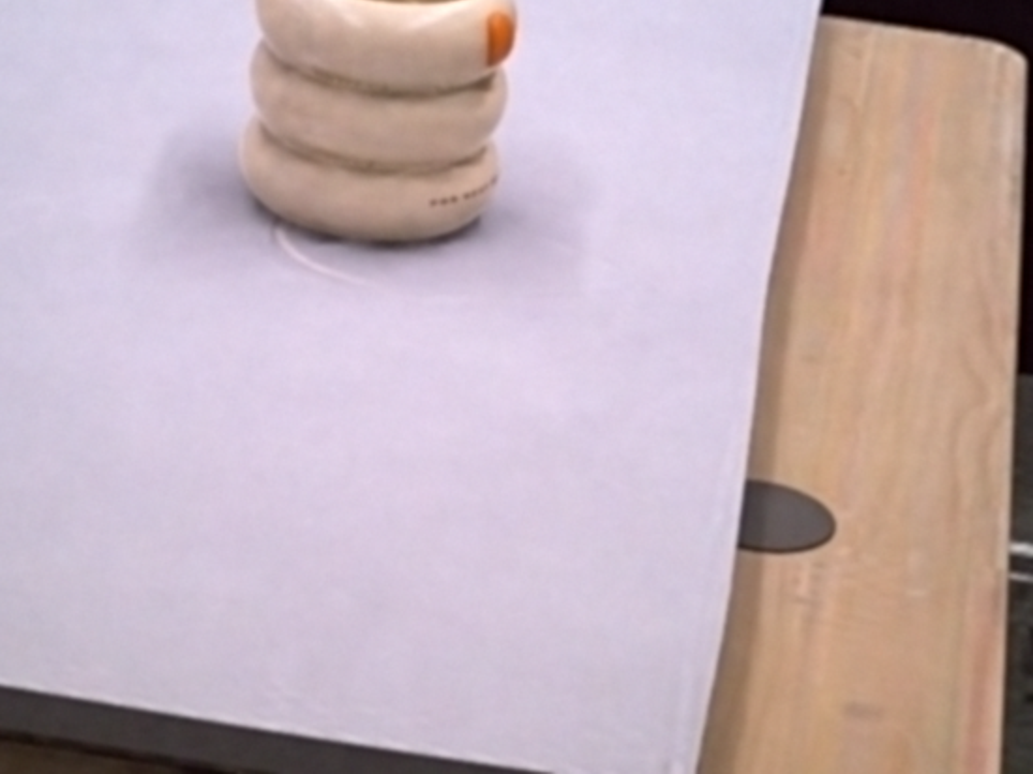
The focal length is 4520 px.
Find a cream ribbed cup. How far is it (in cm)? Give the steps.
Location: (390, 75)
Opposite edges: (247, 74), (507, 100)
Size in pixels = sqrt((507 - 247)^2 + (100 - 74)^2) = 261 px
True size ≈ 10.3 cm
Depth = focal length * true size / size in pixels = 4520 * 10.3 / 261 = 178.4 cm
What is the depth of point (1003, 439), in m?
1.72
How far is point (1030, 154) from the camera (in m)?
2.94
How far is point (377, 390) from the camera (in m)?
1.65
